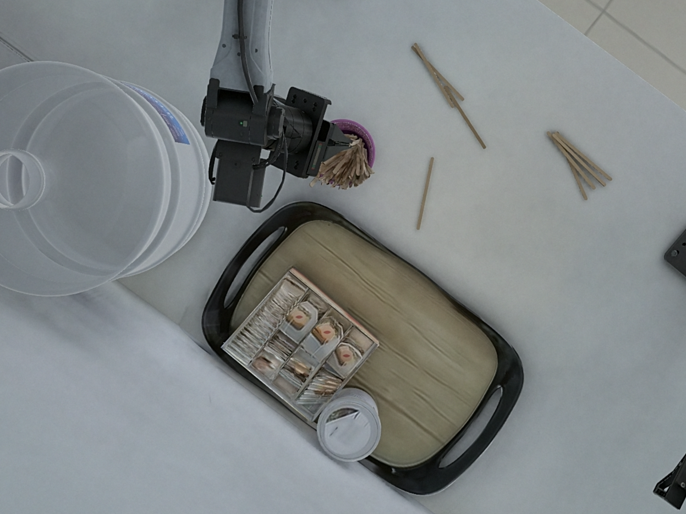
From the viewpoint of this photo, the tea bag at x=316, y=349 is 1.36m away.
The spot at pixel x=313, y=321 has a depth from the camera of 1.37m.
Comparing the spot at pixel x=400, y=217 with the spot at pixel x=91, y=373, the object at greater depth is the spot at pixel x=400, y=217.
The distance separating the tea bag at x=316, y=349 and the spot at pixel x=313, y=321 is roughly 0.04m.
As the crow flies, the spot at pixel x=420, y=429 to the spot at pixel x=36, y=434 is 0.72m.
